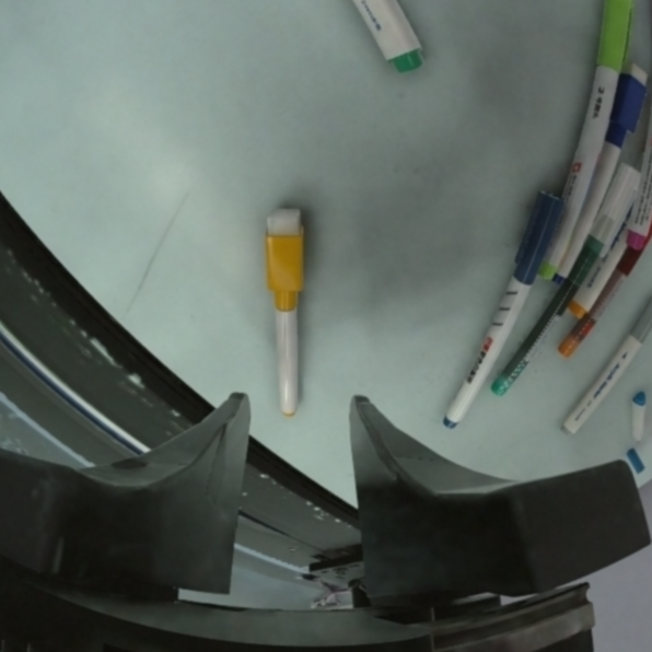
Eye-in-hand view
With the gripper as reference, the green pen at column 552, row 318 sits to the right.
From the lens, the white pen at column 288, row 334 is about 6.0in away.
Along the tool axis, the green pen at column 552, row 318 sits beyond the tool tip by 1.2in.
The approach-axis offset between the TCP and the surface at column 60, row 219 is 1.7in.
